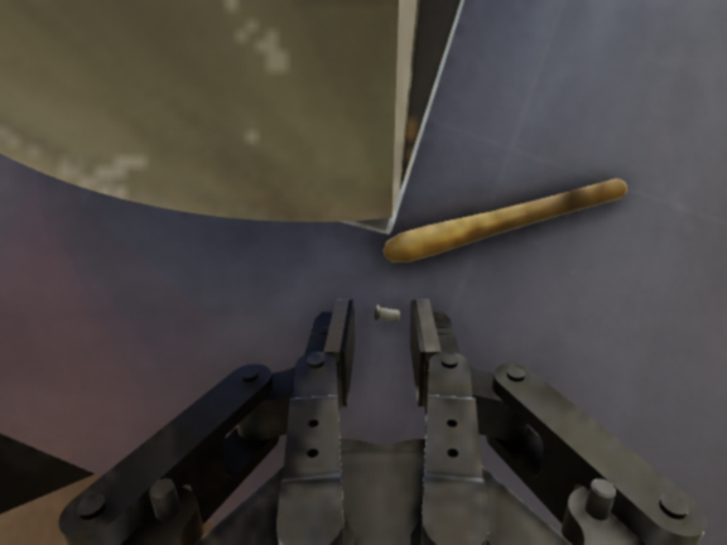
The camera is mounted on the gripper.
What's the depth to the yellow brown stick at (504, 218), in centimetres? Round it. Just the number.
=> 20
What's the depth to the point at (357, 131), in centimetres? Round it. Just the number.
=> 9
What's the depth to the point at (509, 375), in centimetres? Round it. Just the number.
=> 13
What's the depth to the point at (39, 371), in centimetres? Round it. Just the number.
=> 21
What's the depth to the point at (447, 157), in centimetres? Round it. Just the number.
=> 22
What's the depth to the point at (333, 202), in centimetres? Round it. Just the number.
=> 13
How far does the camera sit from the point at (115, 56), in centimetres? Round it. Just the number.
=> 7
